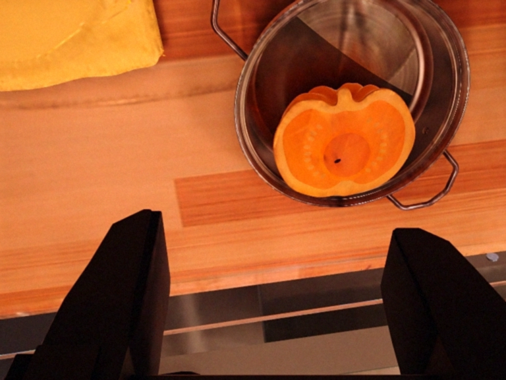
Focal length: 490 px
To fit around the orange pumpkin at [357, 130], the fingers should spread six centimetres.
From where the picture was taken, the orange pumpkin at [357, 130] is about twenty-one centimetres away.
